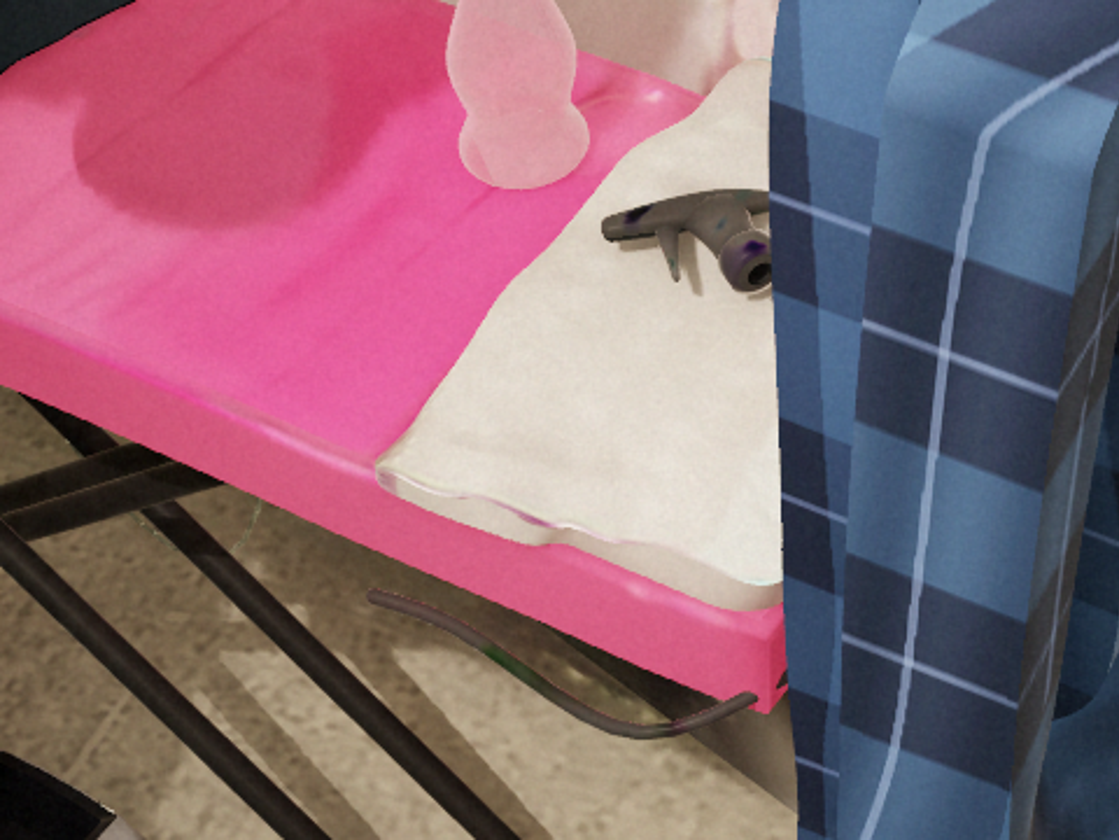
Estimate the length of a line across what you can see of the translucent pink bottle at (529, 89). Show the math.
Real size ≈ 5.8 cm
Opposite edges: (459, 99), (573, 83)
Apparent size = √((573 - 459)² + (99 - 83)²) = 115 px
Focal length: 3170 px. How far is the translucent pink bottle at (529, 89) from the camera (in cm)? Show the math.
Depth = focal length · real size / apparent size = 3170 · 5.8 / 115 = 159.9 cm
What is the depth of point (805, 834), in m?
1.13
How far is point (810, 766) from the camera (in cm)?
110.3
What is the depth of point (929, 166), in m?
0.83
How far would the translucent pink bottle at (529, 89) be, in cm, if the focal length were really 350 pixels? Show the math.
Depth = focal length · real size / apparent size = 350 · 5.8 / 115 = 17.7 cm
